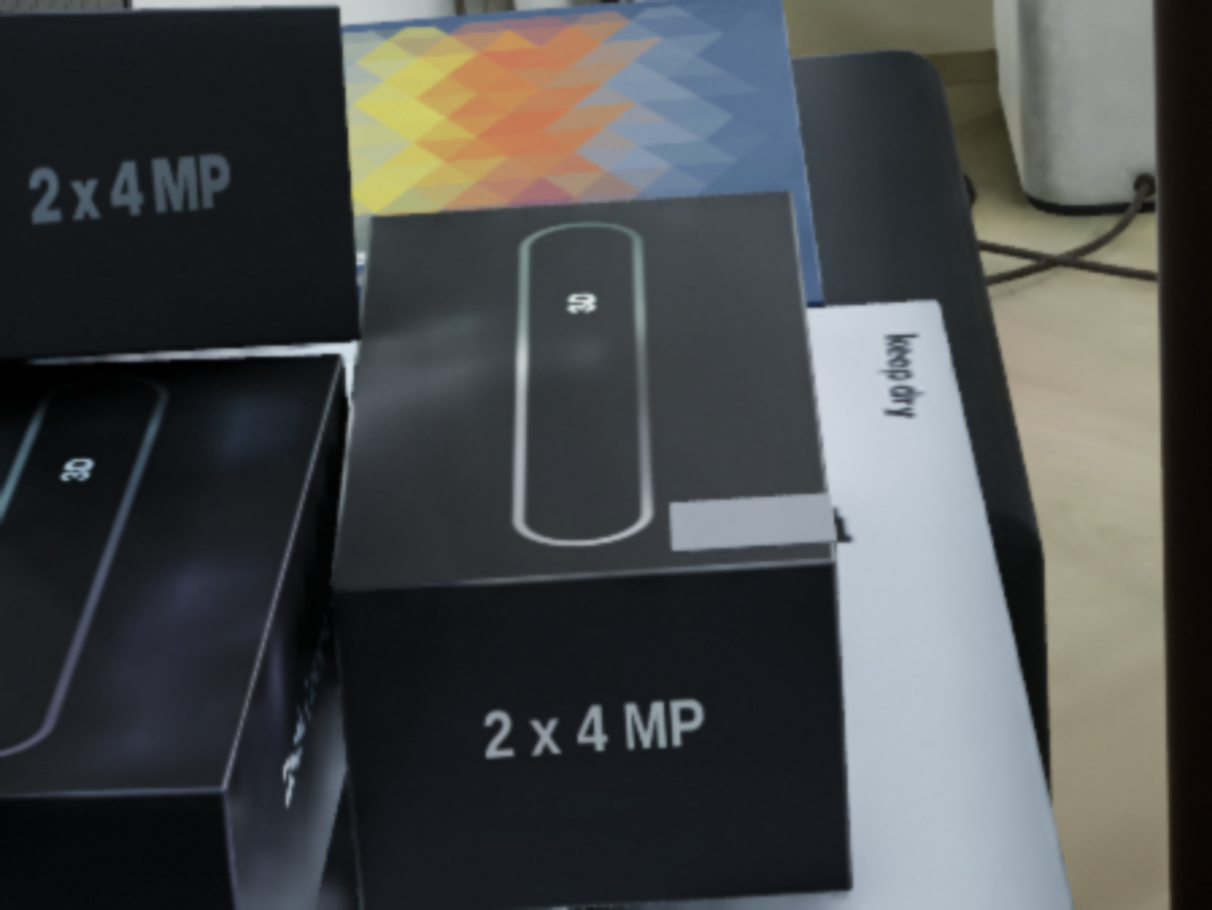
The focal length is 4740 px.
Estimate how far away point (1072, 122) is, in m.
2.723
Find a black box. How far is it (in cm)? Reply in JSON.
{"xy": [632, 727], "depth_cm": 95.0}
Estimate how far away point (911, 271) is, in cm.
145.1
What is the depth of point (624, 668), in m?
0.945
